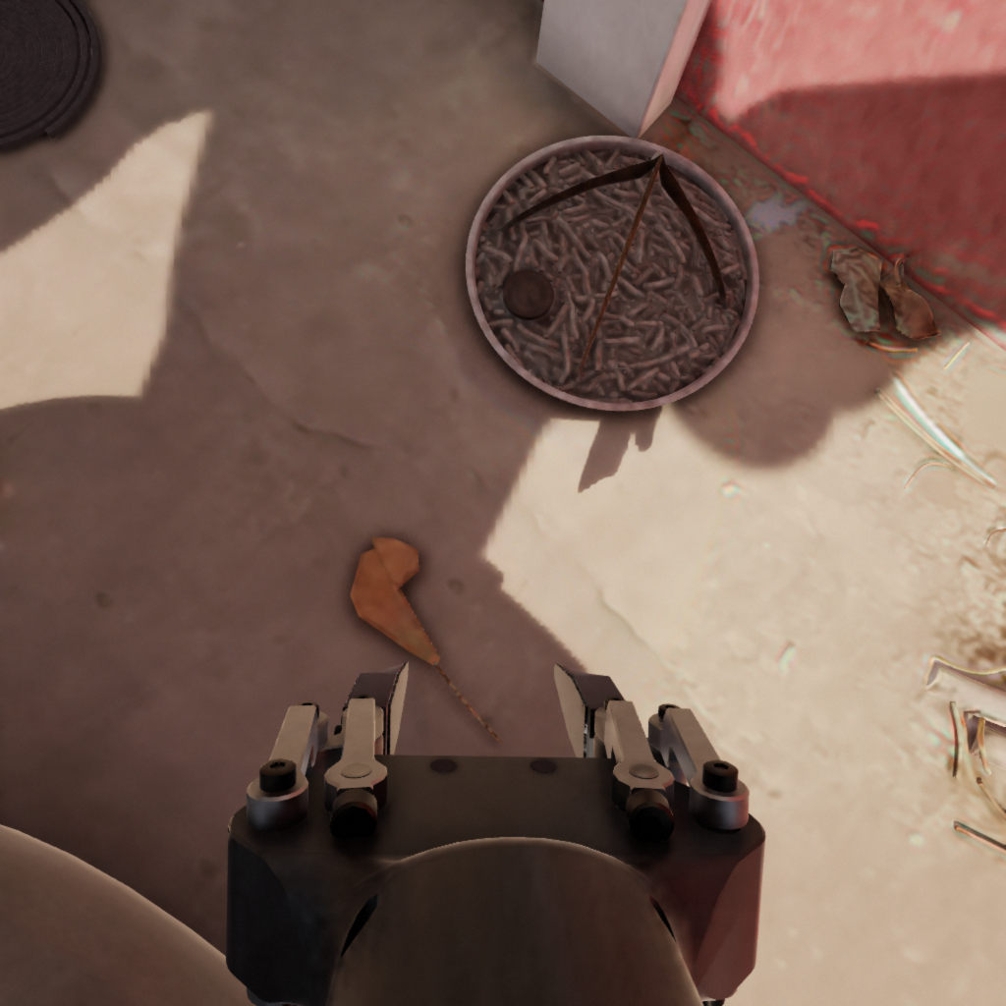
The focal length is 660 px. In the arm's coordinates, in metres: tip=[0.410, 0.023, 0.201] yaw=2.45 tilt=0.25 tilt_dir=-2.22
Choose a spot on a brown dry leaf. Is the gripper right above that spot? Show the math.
Brown dry leaf: at (378, 566)
Going straight down, the gripper lands at: (476, 653)
Gap right in the image ≈ -0.051 m
Gap up in the image ≈ 0.042 m
Image right, in the arm's axes = (cos(yaw), sin(yaw)) = (cos(2.45), sin(2.45)) = (-0.770, 0.638)
Image up, in the arm's axes = (-sin(yaw), cos(yaw)) = (-0.638, -0.770)
Move = gap right × image right + gap up × image up = -0.051 × (-0.770, 0.638) + 0.042 × (-0.638, -0.770) = (0.012, -0.065) m
Goal = tip + move = (0.410, 0.023) + (0.012, -0.065) = (0.422, -0.042) m
Length of the move = √(0.012² + (-0.065)²) = 0.066 m
Lined up (within 0.02 m)? 0.066 ≥ 0.02, so no
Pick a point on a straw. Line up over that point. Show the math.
Straw: at (907, 421)
Going straight down, the gripper lands at: (476, 653)
Gap right in the image ≈ 0.236 m
Gap up in the image ≈ 0.128 m
Image right, in the arm's axes = (cos(yaw), sin(yaw)) = (cos(2.45), sin(2.45)) = (-0.770, 0.638)
Image up, in the arm's axes = (-sin(yaw), cos(yaw)) = (-0.638, -0.770)
Move = gap right × image right + gap up × image up = 0.236 × (-0.770, 0.638) + 0.128 × (-0.638, -0.770) = (-0.263, 0.052) m
Goal = tip + move = (0.410, 0.023) + (-0.263, 0.052) = (0.147, 0.075) m
Length of the move = √((-0.263)² + 0.052²) = 0.268 m
Lined up already (within 0.02 m)? 0.268 ≥ 0.02, so no
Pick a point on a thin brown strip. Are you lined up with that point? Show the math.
Thin brown strip: at (698, 229)
Going straight down, the gripper lands at: (476, 653)
Gap right in the image ≈ 0.098 m
Gap up in the image ≈ 0.198 m
Image right, in the arm's axes = (cos(yaw), sin(yaw)) = (cos(2.45), sin(2.45)) = (-0.770, 0.638)
Image up, in the arm's axes = (-sin(yaw), cos(yaw)) = (-0.638, -0.770)
Move = gap right × image right + gap up × image up = 0.098 × (-0.770, 0.638) + 0.198 × (-0.638, -0.770) = (-0.202, -0.090) m
Goal = tip + move = (0.410, 0.023) + (-0.202, -0.090) = (0.208, -0.067) m
Length of the move = √((-0.202)² + (-0.090)²) = 0.221 m
Lined up (within 0.02 m)? 0.221 ≥ 0.02, so no
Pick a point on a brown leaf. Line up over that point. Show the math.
Brown leaf: at (860, 298)
Going straight down, the gripper lands at: (476, 653)
Gap right in the image ≈ 0.211 m
Gap up in the image ≈ 0.198 m
Image right, in the arm's axes = (cos(yaw), sin(yaw)) = (cos(2.45), sin(2.45)) = (-0.770, 0.638)
Image up, in the arm's axes = (-sin(yaw), cos(yaw)) = (-0.638, -0.770)
Move = gap right × image right + gap up × image up = 0.211 × (-0.770, 0.638) + 0.198 × (-0.638, -0.770) = (-0.289, -0.018) m
Goal = tip + move = (0.410, 0.023) + (-0.289, -0.018) = (0.121, 0.005) m
Length of the move = √((-0.289)² + (-0.018)²) = 0.290 m
Lined up already (within 0.02 m)? 0.290 ≥ 0.02, so no
